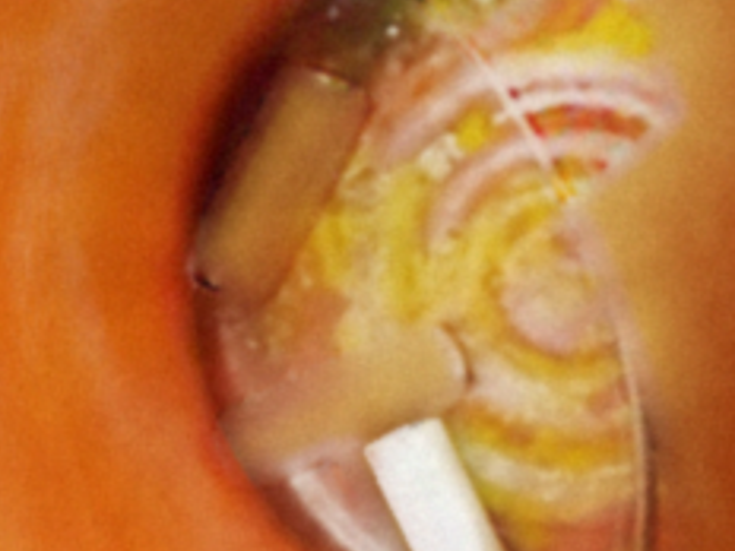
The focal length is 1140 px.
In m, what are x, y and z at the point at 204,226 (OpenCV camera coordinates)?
(-0.046, -0.014, 0.321)

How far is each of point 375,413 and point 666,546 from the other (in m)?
0.08

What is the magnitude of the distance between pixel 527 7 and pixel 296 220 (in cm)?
8.2

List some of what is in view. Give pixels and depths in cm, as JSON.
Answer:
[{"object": "short tube", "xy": [460, 527], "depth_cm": 28.9}]

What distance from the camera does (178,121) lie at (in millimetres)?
290

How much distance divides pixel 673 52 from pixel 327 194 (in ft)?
0.31

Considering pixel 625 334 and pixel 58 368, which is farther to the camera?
pixel 625 334

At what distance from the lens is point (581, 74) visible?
294 mm

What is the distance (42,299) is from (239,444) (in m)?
0.09

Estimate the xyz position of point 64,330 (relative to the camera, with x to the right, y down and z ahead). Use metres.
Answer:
(-0.070, 0.013, 0.260)

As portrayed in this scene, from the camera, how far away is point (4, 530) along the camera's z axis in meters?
0.23

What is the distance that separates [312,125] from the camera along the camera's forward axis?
31.1cm

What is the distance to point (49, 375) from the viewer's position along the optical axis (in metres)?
0.25

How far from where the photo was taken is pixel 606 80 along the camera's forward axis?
0.961 ft

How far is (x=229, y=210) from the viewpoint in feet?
1.04

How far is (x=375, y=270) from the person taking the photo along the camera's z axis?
31.0 cm
